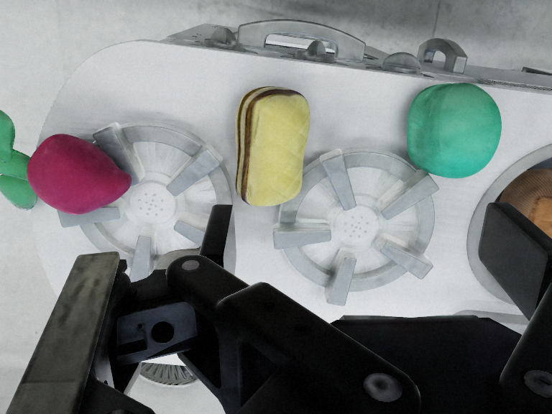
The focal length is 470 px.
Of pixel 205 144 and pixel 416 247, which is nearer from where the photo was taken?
pixel 205 144

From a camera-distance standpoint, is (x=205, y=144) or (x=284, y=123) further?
(x=205, y=144)

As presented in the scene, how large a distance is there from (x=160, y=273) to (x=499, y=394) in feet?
0.266

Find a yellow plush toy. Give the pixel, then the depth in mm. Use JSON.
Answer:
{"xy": [264, 138], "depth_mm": 318}

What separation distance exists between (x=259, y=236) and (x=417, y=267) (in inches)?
5.39

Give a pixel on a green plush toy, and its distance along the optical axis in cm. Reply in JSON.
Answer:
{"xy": [443, 123], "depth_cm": 31.7}

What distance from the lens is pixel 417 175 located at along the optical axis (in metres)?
0.367

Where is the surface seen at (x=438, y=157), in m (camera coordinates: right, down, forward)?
(0.113, -0.035, 0.325)

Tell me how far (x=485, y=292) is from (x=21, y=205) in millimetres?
409

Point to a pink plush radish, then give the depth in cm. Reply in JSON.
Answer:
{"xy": [78, 185], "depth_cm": 31.8}

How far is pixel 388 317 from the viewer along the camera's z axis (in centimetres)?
10.0

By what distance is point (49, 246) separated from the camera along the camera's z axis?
0.406 meters

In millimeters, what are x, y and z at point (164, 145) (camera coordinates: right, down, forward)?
(-88, -49, 369)

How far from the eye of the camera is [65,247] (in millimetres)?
407

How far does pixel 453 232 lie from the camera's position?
0.408 m

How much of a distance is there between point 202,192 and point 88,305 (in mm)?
296

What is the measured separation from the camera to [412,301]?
1.433ft

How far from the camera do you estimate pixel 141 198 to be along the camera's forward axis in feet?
1.236

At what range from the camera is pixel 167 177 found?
0.375 m

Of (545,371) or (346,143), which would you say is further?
(346,143)
